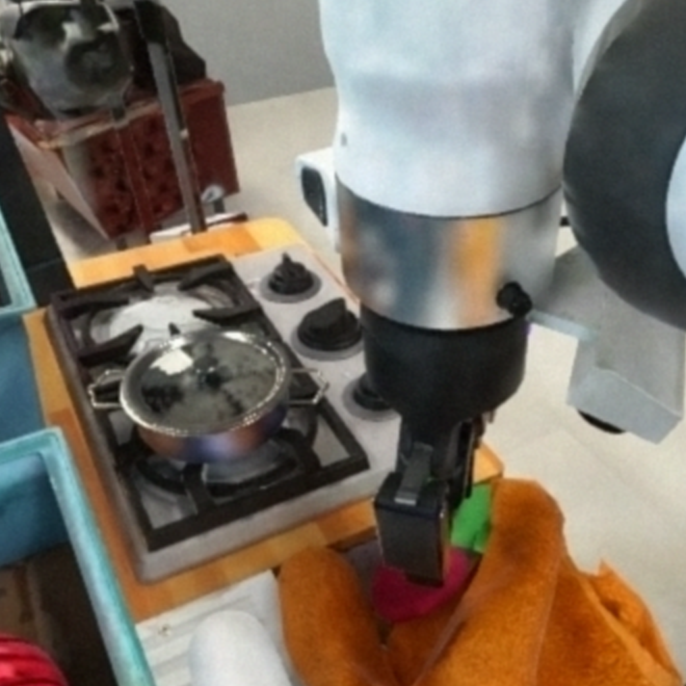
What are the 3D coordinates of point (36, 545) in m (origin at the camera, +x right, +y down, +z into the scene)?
(-0.114, 0.078, 0.306)

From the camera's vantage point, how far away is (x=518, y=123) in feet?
0.831

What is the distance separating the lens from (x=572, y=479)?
1238mm

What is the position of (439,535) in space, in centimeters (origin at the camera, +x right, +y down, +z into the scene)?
(4.2, 8.4, 32.7)

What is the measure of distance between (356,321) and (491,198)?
33.3 cm

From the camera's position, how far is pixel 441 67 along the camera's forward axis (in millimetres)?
237

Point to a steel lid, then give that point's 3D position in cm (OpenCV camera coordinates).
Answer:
(200, 379), at (-8.2, 2.4, 47.9)

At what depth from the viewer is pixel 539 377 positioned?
1.456m

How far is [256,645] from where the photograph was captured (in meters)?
0.167

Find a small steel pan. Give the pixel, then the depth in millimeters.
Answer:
(231, 445), 457 millimeters

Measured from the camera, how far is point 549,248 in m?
0.293

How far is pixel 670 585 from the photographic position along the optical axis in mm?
1054

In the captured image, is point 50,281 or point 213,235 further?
point 213,235

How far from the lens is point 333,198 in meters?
0.313

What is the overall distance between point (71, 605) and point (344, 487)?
21.5cm

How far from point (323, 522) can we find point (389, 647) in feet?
0.283

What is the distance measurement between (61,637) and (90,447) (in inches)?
10.53
